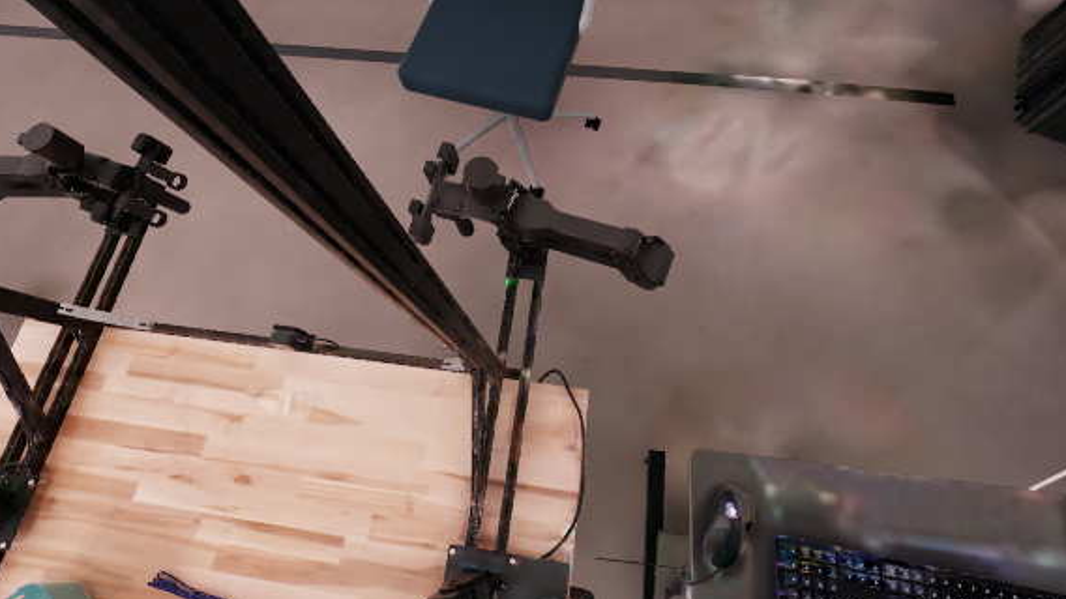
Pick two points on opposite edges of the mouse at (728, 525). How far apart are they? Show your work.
True size ≈ 12.1 cm
Endpoints: (715, 567), (741, 490)
Size in the image = sqrt((741 - 715)^2 + (567 - 490)^2) = 81 px
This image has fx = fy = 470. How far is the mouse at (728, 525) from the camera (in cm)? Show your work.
Distance = focal length * true size / size in the image = 470 * 12.1 / 81 = 70.2 cm
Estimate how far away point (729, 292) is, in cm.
180.0
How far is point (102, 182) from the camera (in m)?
0.868
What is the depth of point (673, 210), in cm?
192.6
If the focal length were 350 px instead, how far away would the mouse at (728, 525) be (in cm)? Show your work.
Distance = focal length * true size / size in the image = 350 * 12.1 / 81 = 52.3 cm
